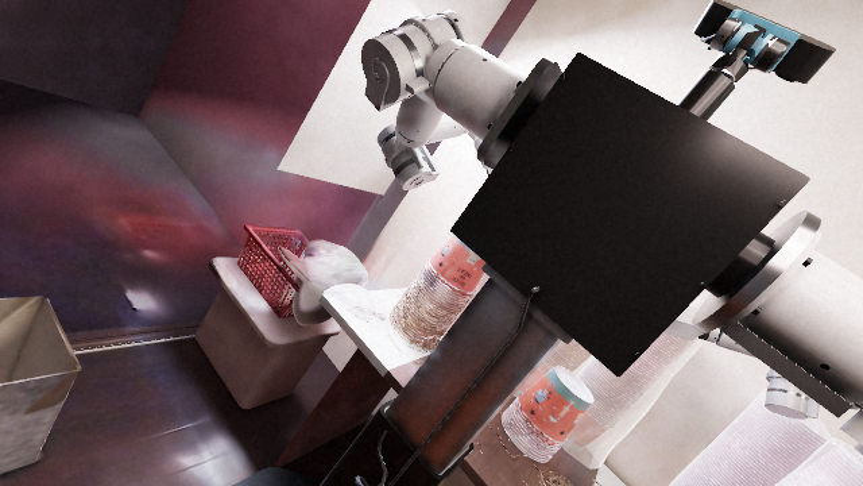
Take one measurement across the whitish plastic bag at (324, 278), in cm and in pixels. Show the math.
Physical span ~ 21.2 cm
Edge pixels: (298, 285), (365, 268)
Apparent span = sqrt((365 - 298)**2 + (285 - 268)**2) = 69 px
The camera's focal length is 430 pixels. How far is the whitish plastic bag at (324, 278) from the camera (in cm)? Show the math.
Depth = focal length * physical span / apparent span = 430 * 21.2 / 69 = 132.1 cm
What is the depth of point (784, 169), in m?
0.43
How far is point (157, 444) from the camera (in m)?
1.21
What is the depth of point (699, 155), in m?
0.47
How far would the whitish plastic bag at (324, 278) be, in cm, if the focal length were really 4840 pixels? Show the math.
Depth = focal length * physical span / apparent span = 4840 * 21.2 / 69 = 1487.1 cm
